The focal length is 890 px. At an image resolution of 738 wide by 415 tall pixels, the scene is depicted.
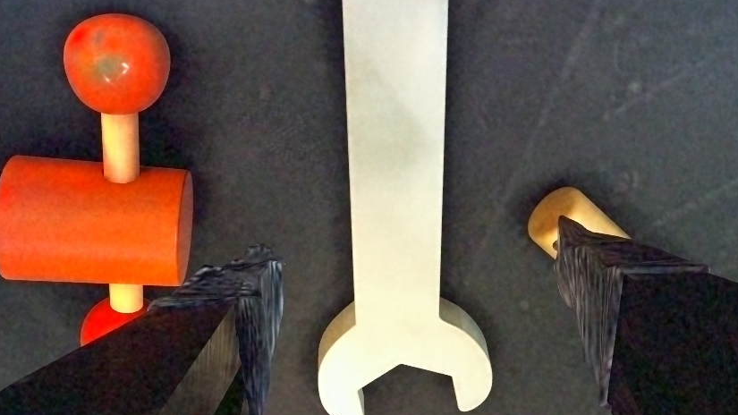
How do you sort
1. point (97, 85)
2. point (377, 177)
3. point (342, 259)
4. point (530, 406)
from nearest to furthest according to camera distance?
point (97, 85)
point (377, 177)
point (342, 259)
point (530, 406)

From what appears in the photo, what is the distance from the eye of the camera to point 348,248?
0.701 ft

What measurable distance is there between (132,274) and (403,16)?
0.076 meters

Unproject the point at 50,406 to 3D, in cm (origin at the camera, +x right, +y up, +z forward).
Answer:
(-3.2, -2.0, 9.0)

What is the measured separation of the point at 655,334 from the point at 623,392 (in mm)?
17

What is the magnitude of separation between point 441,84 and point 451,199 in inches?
1.44

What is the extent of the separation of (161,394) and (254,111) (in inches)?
4.25

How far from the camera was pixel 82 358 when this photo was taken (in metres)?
0.102

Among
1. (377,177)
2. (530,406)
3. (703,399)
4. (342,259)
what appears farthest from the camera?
(530,406)

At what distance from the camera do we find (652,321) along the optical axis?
0.113 metres

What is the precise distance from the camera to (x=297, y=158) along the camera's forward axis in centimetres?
19.9

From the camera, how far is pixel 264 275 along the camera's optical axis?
0.440 feet

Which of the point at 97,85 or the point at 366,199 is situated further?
the point at 366,199

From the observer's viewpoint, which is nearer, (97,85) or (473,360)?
(97,85)

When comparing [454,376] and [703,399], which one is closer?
[703,399]

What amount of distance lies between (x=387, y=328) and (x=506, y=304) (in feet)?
0.107

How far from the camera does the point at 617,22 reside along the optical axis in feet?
0.603

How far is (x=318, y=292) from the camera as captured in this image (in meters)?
0.221

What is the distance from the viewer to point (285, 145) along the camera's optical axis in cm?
19.7

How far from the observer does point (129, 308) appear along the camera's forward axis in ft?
0.649

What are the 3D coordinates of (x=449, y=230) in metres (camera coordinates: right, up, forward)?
(0.019, -0.005, 0.212)

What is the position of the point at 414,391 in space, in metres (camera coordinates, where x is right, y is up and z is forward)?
(0.012, -0.050, 0.242)

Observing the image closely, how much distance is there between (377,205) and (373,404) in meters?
0.074
